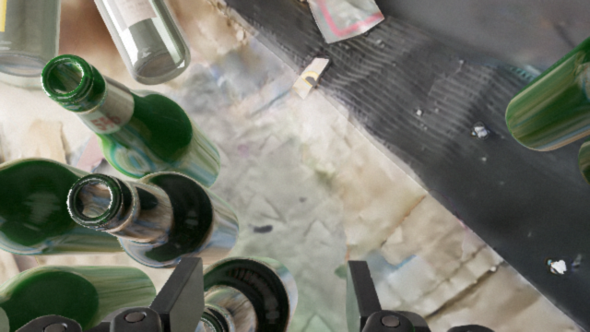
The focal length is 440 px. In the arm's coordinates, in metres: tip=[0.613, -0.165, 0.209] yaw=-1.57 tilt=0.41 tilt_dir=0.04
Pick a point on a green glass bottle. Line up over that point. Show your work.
Green glass bottle: pixel (157, 134)
Where the gripper would land: (299, 260)
Gap right in the picture ~ -0.095 m
Gap up in the picture ~ 0.086 m
Picture right, in the arm's axes = (cos(yaw), sin(yaw)) = (cos(-1.57), sin(-1.57)) = (0.001, -1.000)
Picture up, in the arm's axes = (-sin(yaw), cos(yaw)) = (1.000, 0.001)
Move = gap right * picture right + gap up * picture up = -0.095 * (0.001, -1.000) + 0.086 * (1.000, 0.001) = (0.086, 0.095) m
New position = tip + move = (0.613, -0.165) + (0.086, 0.095) = (0.699, -0.070) m
Distance to move = sqrt(0.086**2 + 0.095**2) = 0.128 m
Already lined up (within 0.02 m)? 0.128 >= 0.02, so no
